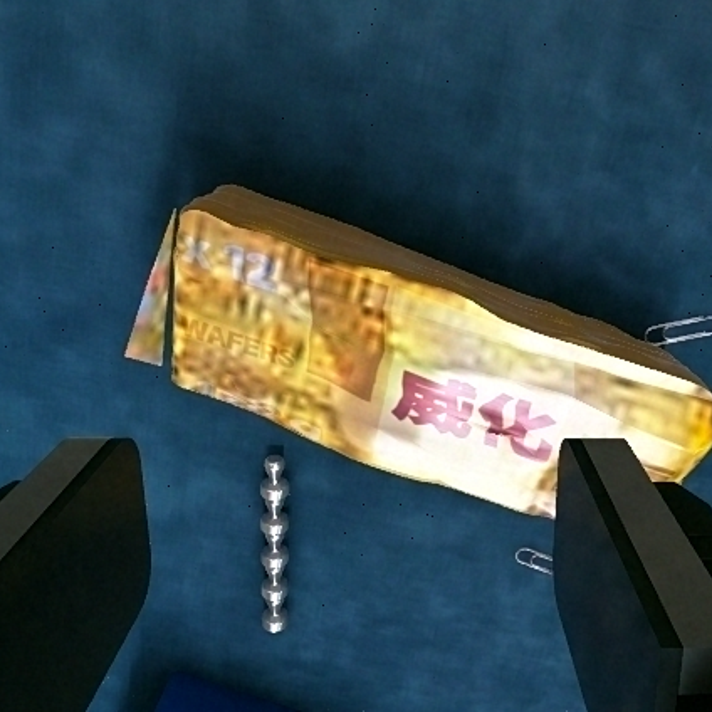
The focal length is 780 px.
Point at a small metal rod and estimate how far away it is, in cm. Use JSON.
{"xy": [276, 526], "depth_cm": 30.2}
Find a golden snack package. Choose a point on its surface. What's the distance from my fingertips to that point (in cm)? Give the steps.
Where the fingertips would meet: at (347, 527), depth ≈ 9.0 cm
Golden snack package: at (482, 410), depth ≈ 23.7 cm
Ahead = object depth − fingertip depth = 23.7 − 9.0 = 14.7 cm
Right of the fingertips ≈ 2.8 cm
Down from the fingertips ≈ 0.6 cm
Distance = √(ahead² + right² + down²) = √(14.7² + 2.8² + 0.6²) = 15.0 cm
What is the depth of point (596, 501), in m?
0.074
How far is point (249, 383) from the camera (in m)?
0.241
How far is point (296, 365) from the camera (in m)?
0.239
